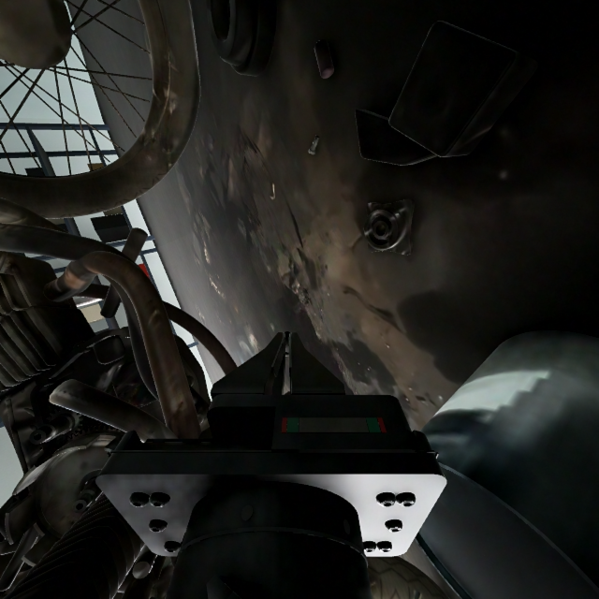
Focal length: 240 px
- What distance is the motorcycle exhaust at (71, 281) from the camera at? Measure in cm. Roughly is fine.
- 27 centimeters.
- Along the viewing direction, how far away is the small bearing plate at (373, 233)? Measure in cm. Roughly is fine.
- 26 centimeters.
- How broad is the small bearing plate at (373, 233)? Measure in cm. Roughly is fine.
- 5 centimeters.
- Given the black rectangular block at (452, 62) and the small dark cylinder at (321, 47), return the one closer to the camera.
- The black rectangular block.
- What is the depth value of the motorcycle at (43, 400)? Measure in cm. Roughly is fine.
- 27 centimeters.
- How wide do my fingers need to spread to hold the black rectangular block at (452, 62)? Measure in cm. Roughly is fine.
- 7 centimeters.
